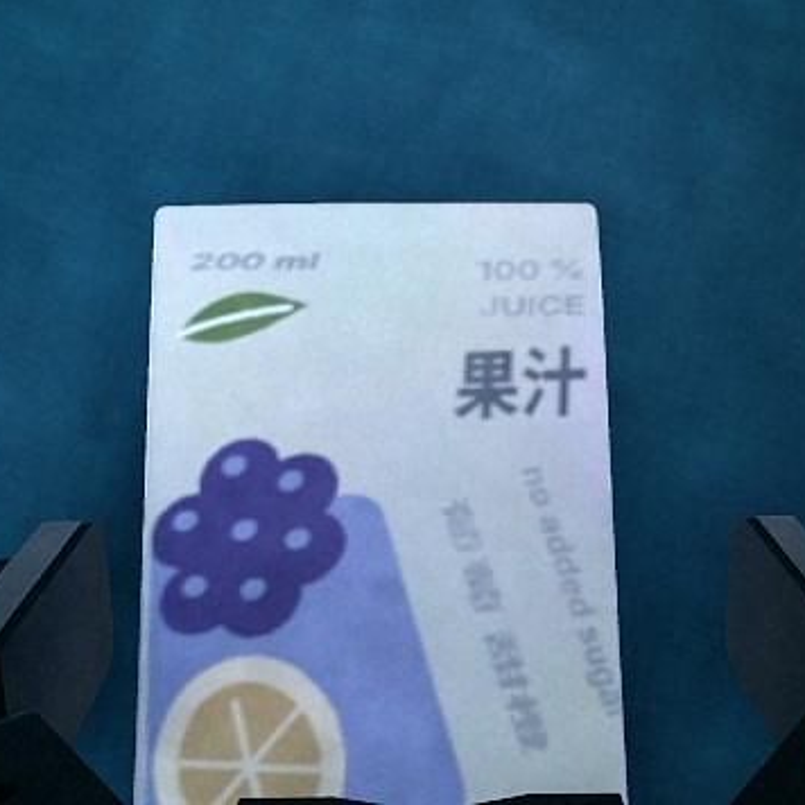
How much does the wrist need to advance for the fingertips to be even with the spot at column 457, row 238? In cm, please. around 1 centimetre
how far should the hand go to the side and up or down to be in front of the spot at column 457, row 238
In cm, please. 1 centimetre right and 5 centimetres up
Please report the left/right offset of the spot at column 161, row 261 from the gripper. In cm, please. 4 centimetres left
